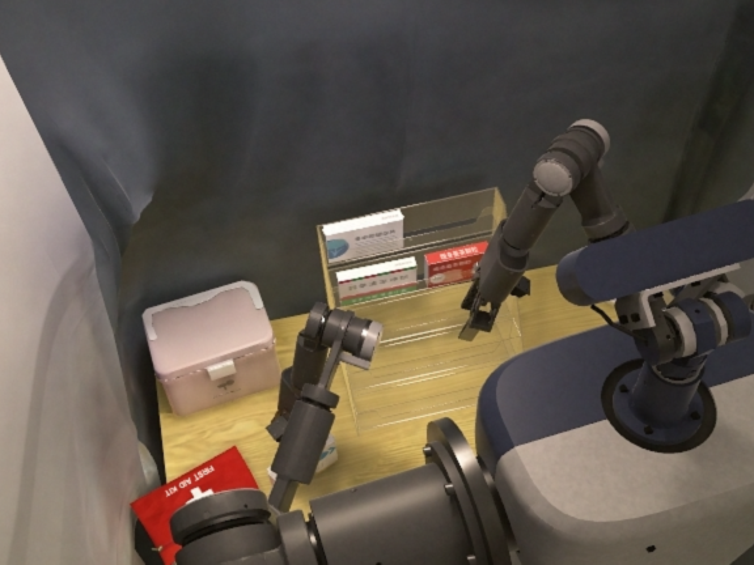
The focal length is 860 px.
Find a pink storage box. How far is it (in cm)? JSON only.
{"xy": [219, 356], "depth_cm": 150.4}
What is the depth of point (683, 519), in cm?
67.3
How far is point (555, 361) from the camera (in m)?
0.759
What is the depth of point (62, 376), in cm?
114.2
